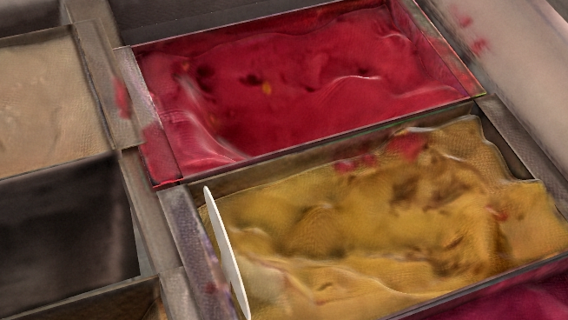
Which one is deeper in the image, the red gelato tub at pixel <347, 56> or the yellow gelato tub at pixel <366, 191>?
The red gelato tub

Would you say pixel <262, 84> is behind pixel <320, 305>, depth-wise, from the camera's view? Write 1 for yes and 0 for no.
1

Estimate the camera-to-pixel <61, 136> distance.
17.2 inches

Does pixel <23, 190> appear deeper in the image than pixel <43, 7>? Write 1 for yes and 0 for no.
0

